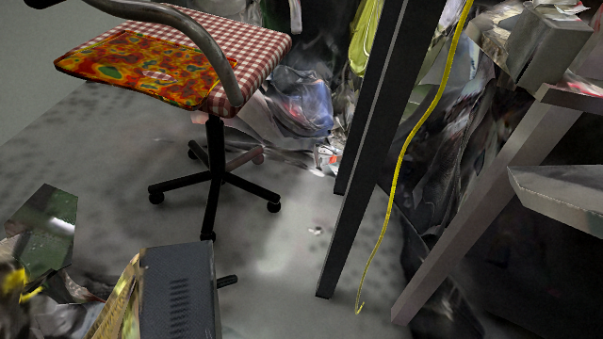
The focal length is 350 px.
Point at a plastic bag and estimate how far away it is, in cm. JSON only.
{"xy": [308, 106], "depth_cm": 129.9}
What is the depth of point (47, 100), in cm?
137.9
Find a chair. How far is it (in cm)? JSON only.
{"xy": [266, 52], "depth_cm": 77.6}
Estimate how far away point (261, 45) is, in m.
0.80
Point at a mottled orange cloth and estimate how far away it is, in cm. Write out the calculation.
Position in the image: (122, 66)
Opposite edges: (84, 47), (215, 86)
Size in pixels = sqrt((215 - 84)^2 + (86 - 47)^2) = 137 px
Real size: about 27.8 cm
Depth = focal length * real size / size in pixels = 350 * 27.8 / 137 = 71.0 cm
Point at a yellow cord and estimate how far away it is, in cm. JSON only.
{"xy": [445, 75], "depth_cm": 27.8}
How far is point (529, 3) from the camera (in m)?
0.52
